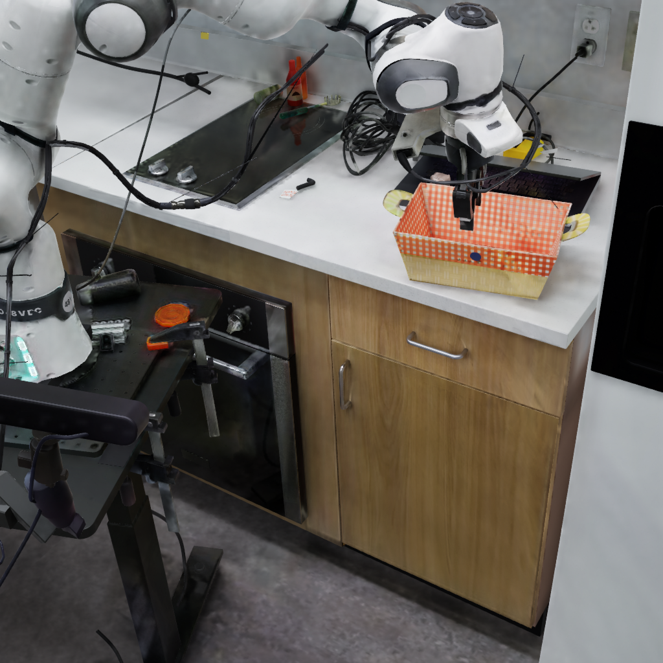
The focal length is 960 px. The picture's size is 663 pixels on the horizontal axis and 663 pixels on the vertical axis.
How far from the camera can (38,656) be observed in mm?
2071

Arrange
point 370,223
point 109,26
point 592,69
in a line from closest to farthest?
point 109,26, point 370,223, point 592,69

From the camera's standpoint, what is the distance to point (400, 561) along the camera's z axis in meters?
2.060

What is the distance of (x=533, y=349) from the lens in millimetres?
1556

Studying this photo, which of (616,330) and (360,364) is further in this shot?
(360,364)

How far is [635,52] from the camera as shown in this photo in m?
1.042

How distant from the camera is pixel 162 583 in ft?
6.113

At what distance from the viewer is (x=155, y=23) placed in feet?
3.691

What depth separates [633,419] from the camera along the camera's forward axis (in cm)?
129.7

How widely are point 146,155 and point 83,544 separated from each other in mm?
959

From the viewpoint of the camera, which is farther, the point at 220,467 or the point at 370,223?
the point at 220,467

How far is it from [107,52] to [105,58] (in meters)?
0.015

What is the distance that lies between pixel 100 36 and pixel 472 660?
1491mm

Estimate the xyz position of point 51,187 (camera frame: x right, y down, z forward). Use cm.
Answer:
(-60.1, -30.9, 205.3)

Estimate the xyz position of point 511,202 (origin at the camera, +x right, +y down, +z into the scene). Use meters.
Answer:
(0.309, -0.221, 1.638)

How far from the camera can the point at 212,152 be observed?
2.037m

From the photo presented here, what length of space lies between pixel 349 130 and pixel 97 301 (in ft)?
2.243
